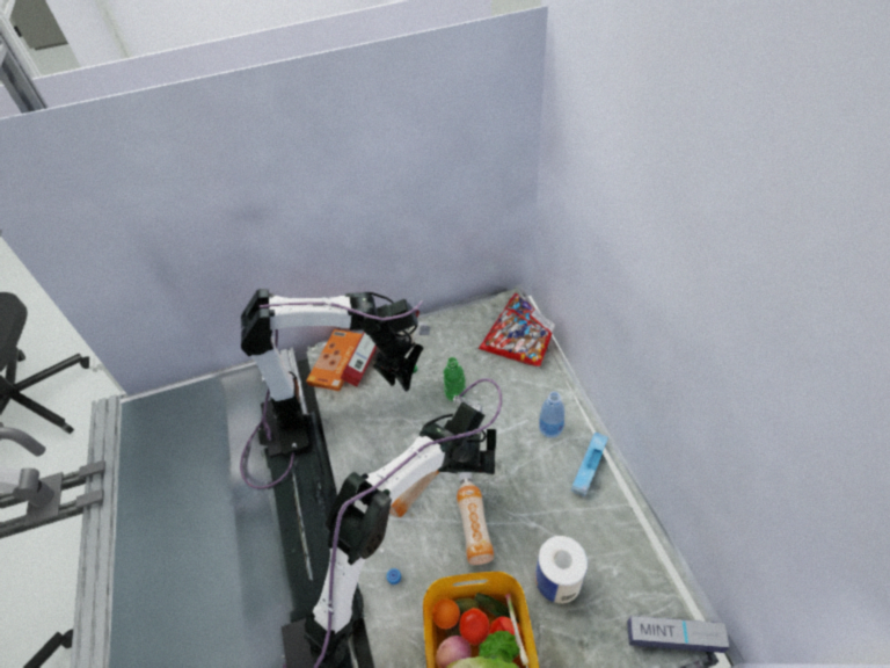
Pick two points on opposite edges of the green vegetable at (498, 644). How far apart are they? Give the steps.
Real span ≈ 7.4 cm
Endpoints: (483, 642), (520, 649)
Apparent span = sqrt((520 - 483)^2 + (649 - 642)^2) = 38 px
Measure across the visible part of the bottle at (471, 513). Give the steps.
Real span ≈ 20.6 cm
Endpoints: (464, 476), (482, 563)
Apparent span = sqrt((482 - 464)^2 + (563 - 476)^2) = 89 px
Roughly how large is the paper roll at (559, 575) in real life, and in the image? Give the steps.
Real span ≈ 15.0 cm
Endpoints: (554, 602), (567, 537)
Apparent span = sqrt((567 - 554)^2 + (602 - 537)^2) = 66 px
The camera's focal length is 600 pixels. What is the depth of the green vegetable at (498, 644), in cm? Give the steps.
Depth = focal length * real span / apparent span = 600 * 7.4 / 38 = 116.8 cm
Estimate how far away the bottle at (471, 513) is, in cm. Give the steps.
Depth = focal length * real span / apparent span = 600 * 20.6 / 89 = 138.9 cm
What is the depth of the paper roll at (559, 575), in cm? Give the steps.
Depth = focal length * real span / apparent span = 600 * 15.0 / 66 = 136.4 cm
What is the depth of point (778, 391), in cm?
92.8
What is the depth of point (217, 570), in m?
1.424
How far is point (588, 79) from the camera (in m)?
1.258
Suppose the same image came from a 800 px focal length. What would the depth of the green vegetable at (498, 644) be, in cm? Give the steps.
Depth = focal length * real span / apparent span = 800 * 7.4 / 38 = 155.8 cm
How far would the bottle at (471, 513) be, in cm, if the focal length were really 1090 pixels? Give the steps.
Depth = focal length * real span / apparent span = 1090 * 20.6 / 89 = 252.3 cm
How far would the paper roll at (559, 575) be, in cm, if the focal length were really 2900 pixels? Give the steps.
Depth = focal length * real span / apparent span = 2900 * 15.0 / 66 = 659.1 cm
